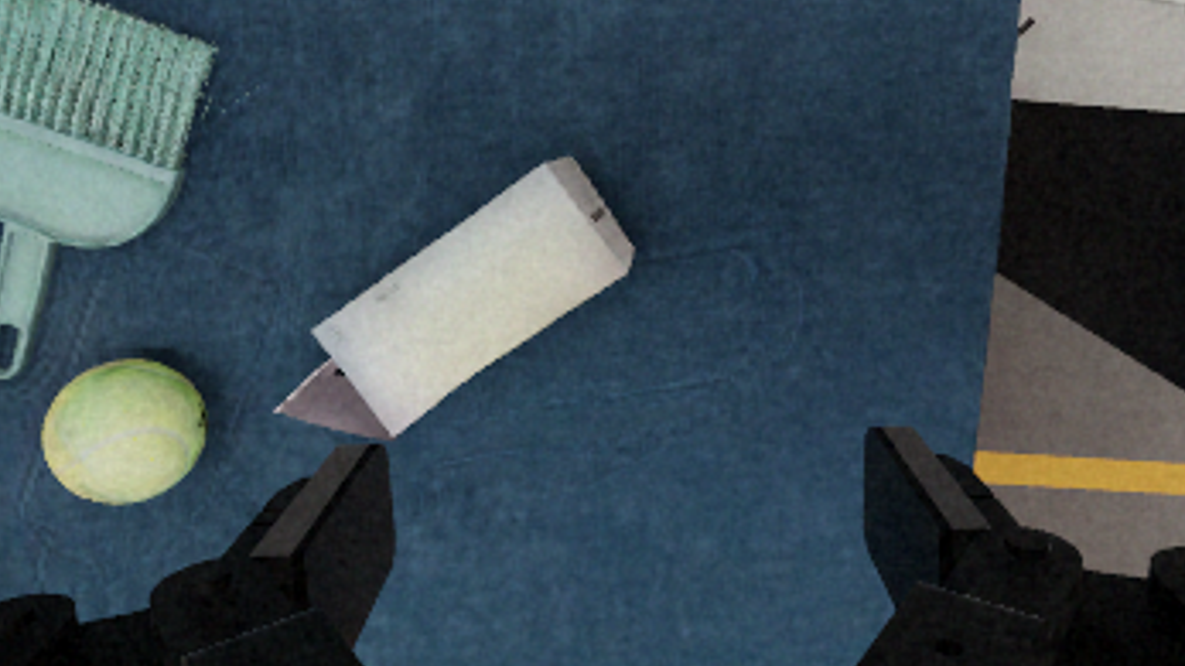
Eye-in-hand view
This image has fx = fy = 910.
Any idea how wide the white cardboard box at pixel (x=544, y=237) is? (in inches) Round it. 2 inches.
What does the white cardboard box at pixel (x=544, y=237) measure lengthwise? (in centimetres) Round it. 17 centimetres.
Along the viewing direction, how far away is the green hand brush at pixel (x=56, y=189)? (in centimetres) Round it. 44 centimetres.
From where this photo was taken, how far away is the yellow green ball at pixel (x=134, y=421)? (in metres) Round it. 0.41 metres.
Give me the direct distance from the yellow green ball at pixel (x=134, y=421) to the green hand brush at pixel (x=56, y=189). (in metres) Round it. 0.12 metres.
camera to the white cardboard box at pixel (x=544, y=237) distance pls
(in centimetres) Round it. 38 centimetres.
